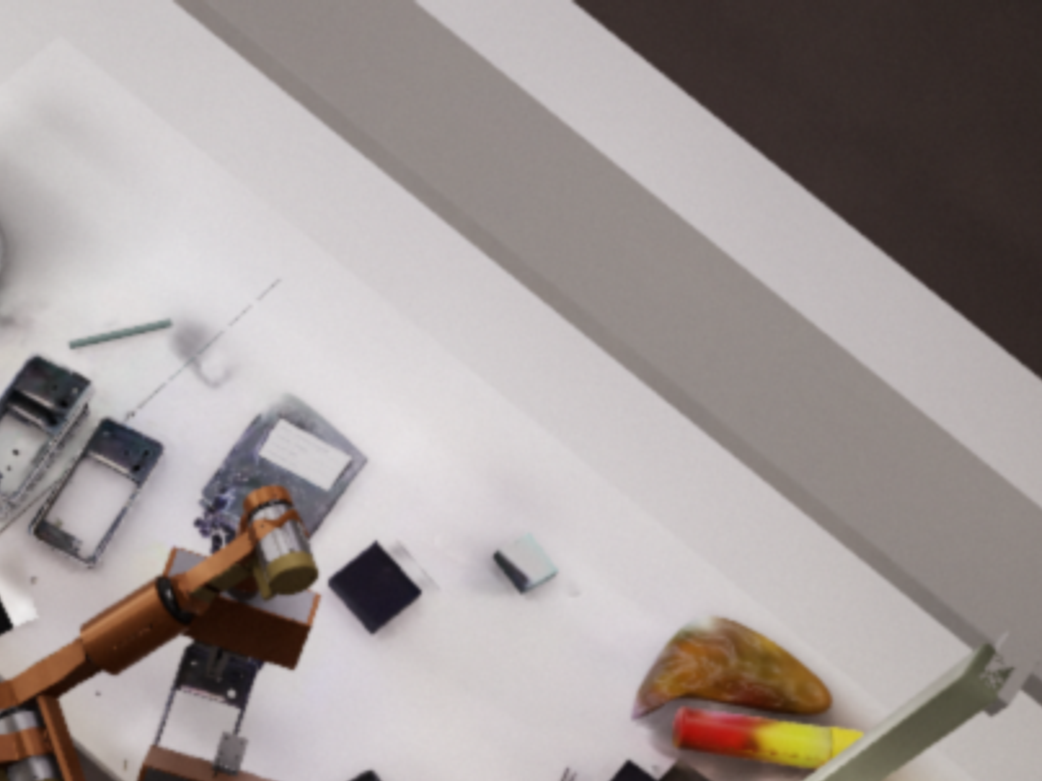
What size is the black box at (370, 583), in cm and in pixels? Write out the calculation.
Physical span: about 8.1 cm
Edge pixels: (351, 560), (396, 615)
Span in the image = sqrt((396 - 351)^2 + (615 - 560)^2) = 71 px
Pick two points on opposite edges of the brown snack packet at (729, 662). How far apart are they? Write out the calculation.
Physical span: about 10.3 cm
Edge pixels: (729, 621), (731, 705)
Span in the image = sqrt((731 - 729)^2 + (705 - 621)^2) = 84 px
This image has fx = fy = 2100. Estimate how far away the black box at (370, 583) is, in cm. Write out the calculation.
Depth = focal length * physical span / span in the image = 2100 * 8.1 / 71 = 239.6 cm
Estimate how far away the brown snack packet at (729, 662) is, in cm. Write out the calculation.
Depth = focal length * physical span / span in the image = 2100 * 10.3 / 84 = 257.5 cm
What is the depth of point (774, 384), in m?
1.559
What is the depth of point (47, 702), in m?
2.033
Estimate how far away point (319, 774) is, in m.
2.295
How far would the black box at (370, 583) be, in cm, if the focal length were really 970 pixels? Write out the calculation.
Depth = focal length * physical span / span in the image = 970 * 8.1 / 71 = 110.7 cm
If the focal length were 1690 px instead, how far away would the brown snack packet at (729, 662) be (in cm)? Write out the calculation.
Depth = focal length * physical span / span in the image = 1690 * 10.3 / 84 = 207.2 cm
